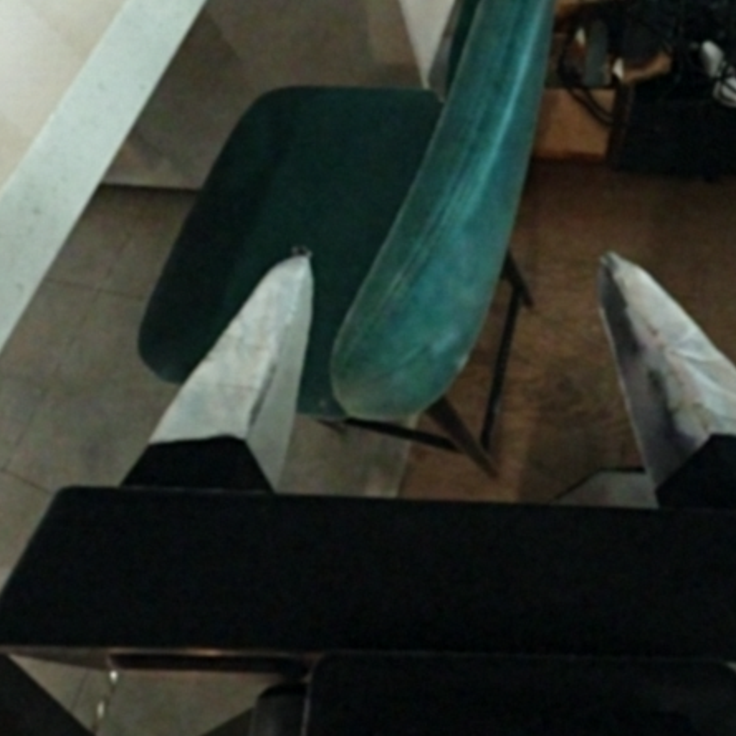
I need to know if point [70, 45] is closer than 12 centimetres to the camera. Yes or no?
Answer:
No
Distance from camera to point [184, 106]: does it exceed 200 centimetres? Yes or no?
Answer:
No
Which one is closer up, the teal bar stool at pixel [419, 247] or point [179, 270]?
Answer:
The teal bar stool at pixel [419, 247]
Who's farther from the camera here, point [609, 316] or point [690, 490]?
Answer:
Point [609, 316]
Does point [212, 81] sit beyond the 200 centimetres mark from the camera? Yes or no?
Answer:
No
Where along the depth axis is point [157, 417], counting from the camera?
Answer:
127.8 centimetres
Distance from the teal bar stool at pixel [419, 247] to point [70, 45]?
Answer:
29.3 centimetres
